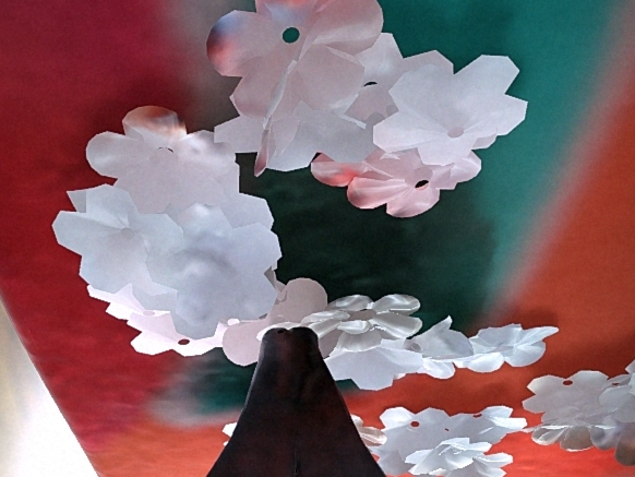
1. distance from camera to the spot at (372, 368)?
15.7 cm or so.
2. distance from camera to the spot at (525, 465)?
21.9 cm or so.
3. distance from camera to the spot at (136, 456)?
20.3 cm or so.
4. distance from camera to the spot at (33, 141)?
11.2 cm or so.
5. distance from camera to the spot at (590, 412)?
17.6 cm or so.
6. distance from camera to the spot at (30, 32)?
9.7 cm or so.
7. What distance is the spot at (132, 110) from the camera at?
It's roughly 10.5 cm from the lens.
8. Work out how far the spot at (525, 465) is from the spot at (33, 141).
~16.9 cm
